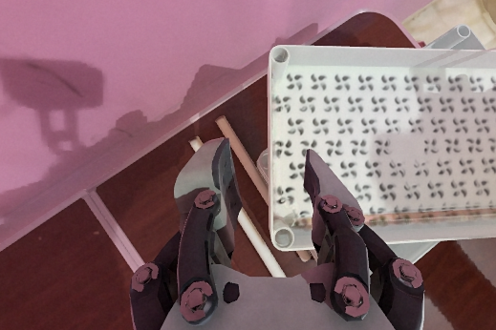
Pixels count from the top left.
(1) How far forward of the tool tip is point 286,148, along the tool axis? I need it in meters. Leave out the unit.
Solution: 0.052
